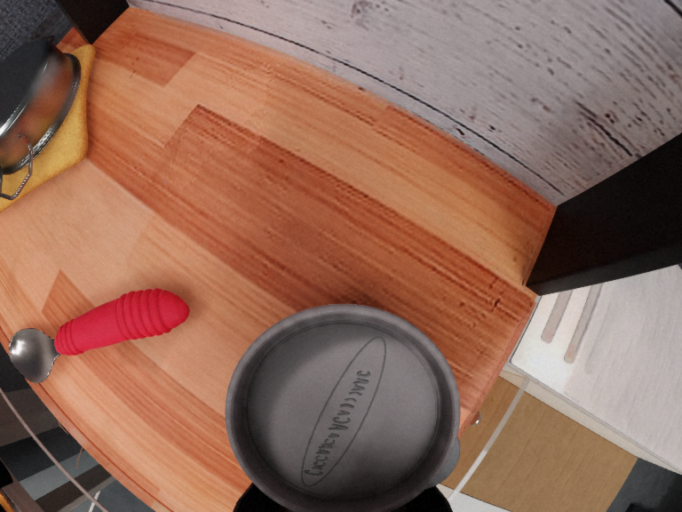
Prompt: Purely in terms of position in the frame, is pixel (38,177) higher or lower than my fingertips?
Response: Higher.

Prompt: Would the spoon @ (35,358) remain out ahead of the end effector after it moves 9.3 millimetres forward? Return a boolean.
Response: True

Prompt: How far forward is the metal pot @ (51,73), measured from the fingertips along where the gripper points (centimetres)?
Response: Around 1.5 centimetres.

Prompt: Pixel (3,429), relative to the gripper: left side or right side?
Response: Left.

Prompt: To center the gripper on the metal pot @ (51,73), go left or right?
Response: Left.

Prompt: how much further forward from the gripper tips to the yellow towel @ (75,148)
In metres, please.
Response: Around 0.034 metres.

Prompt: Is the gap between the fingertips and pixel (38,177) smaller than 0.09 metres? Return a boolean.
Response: False

